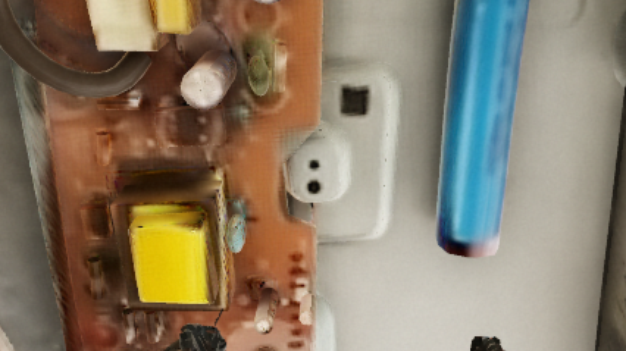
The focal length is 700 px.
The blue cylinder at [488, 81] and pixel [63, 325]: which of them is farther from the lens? pixel [63, 325]
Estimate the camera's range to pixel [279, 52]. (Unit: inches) 6.7 in
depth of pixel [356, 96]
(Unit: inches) 7.5 in
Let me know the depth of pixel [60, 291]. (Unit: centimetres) 19.5 cm
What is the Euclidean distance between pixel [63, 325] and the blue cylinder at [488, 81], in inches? 5.3 in
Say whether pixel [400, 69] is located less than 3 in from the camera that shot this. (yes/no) no
